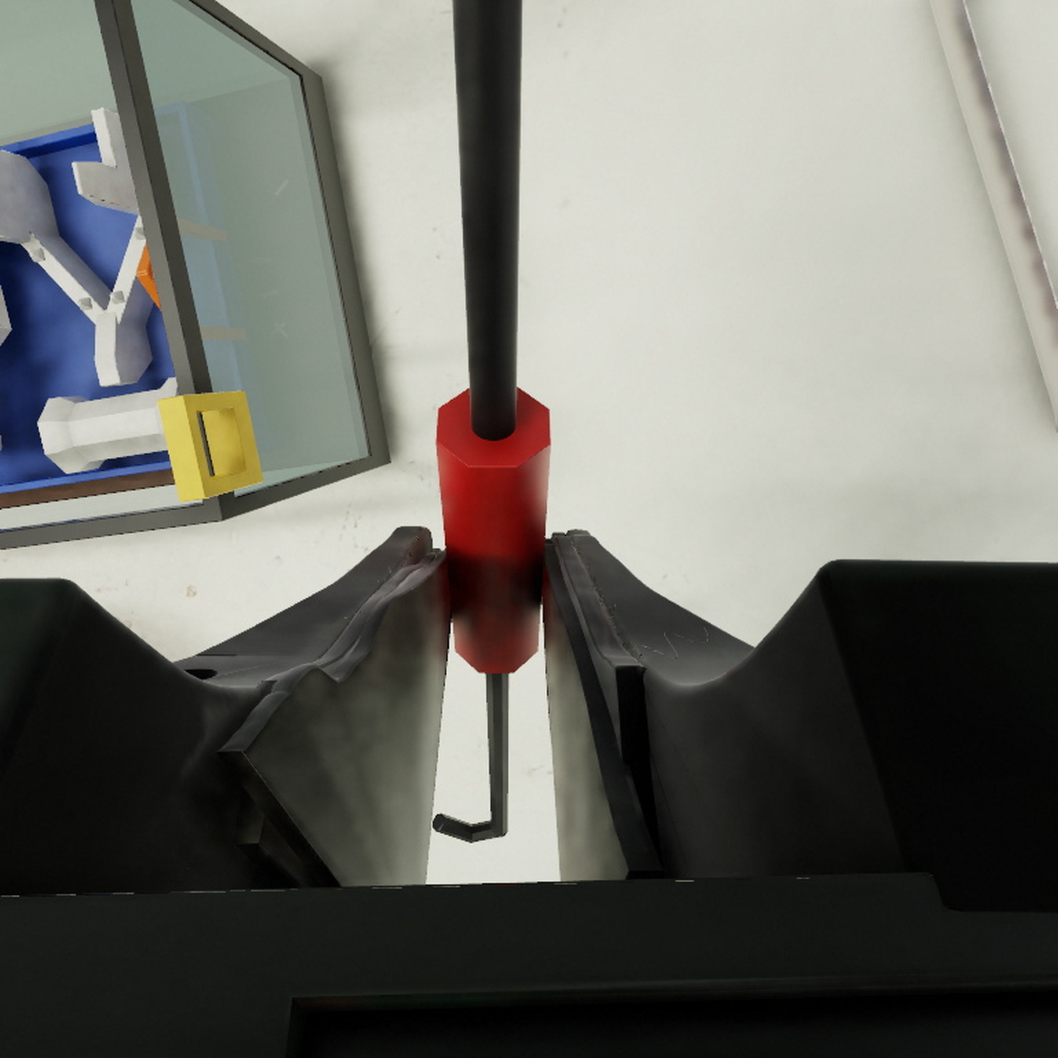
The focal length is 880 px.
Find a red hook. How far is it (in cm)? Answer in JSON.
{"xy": [493, 579], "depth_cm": 13.2}
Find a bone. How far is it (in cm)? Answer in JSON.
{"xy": [94, 424], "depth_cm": 30.5}
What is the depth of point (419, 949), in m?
0.03
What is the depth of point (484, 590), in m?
0.13
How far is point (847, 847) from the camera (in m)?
0.03
